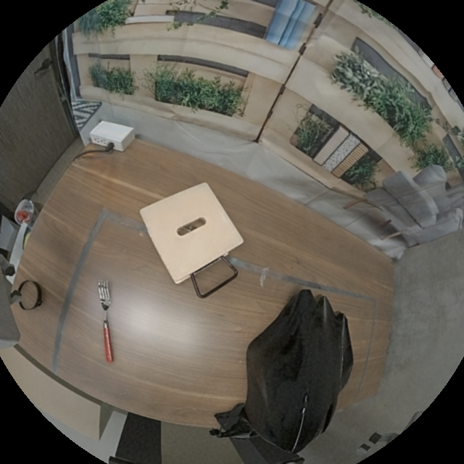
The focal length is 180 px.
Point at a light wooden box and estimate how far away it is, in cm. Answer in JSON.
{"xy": [158, 221], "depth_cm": 30.9}
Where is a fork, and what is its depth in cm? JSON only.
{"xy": [107, 351], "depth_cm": 27.0}
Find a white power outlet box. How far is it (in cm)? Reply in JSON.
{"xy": [103, 131], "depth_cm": 39.6}
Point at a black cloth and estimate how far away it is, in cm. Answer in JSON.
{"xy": [304, 380], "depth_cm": 24.9}
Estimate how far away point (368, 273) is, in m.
0.610
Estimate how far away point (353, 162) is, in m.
0.355
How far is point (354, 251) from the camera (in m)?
0.615
